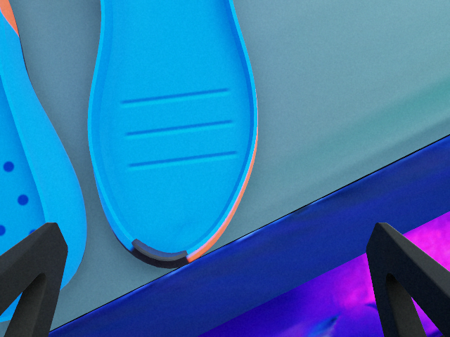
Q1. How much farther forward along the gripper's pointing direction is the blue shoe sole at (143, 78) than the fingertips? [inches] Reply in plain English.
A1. In the gripper's forward direction, the gap from the tips to the blue shoe sole at (143, 78) measures 4.0 inches.

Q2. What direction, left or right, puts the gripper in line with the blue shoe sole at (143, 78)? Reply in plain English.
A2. In the photo, the blue shoe sole at (143, 78) is found to the left of the gripper.

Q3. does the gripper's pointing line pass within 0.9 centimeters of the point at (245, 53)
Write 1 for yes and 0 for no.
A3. 0

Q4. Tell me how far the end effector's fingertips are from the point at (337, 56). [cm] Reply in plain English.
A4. The gap from the gripper tips to the point at (337, 56) is around 14.5 centimeters.

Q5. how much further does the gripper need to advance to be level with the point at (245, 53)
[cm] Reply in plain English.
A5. Only counting the approach direction, the point at (245, 53) is forward of the fingertip plane by 10.2 centimeters.

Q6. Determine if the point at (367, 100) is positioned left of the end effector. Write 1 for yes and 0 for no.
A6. 0

